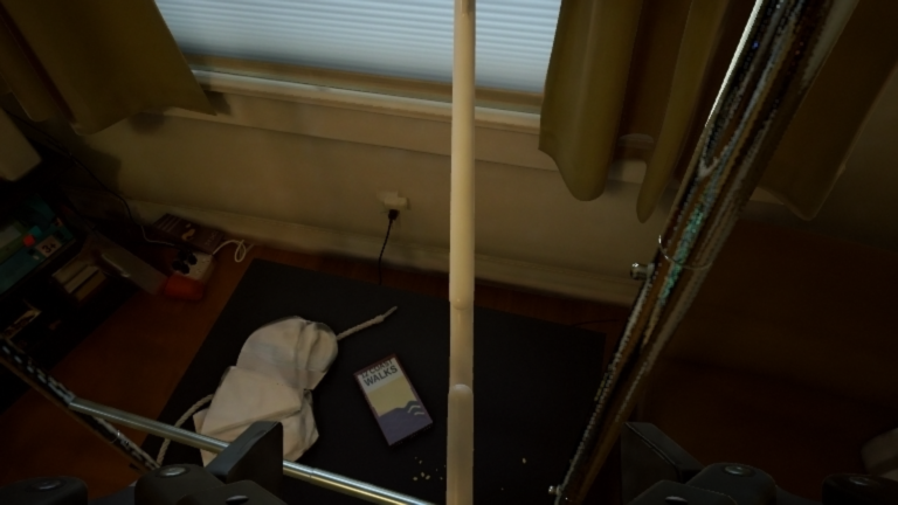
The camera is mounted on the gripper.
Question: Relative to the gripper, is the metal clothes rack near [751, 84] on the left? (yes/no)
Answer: No

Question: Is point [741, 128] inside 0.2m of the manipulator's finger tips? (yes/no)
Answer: Yes

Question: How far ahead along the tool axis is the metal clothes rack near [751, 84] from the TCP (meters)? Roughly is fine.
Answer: 0.02m

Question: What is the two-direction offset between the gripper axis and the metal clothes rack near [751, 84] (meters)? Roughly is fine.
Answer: 0.09m right / 0.11m up

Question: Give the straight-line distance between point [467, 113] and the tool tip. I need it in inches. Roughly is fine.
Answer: 4in

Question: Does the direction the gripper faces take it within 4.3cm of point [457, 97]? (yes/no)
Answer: No

